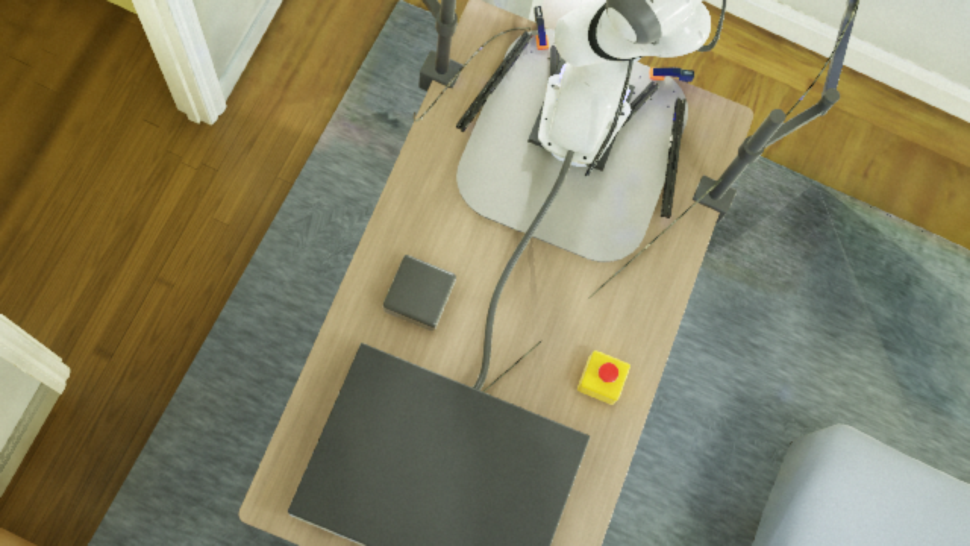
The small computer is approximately eleven centimetres in width.
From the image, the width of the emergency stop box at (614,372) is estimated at eight centimetres.
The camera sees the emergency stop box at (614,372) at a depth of two hundred thirty-one centimetres.
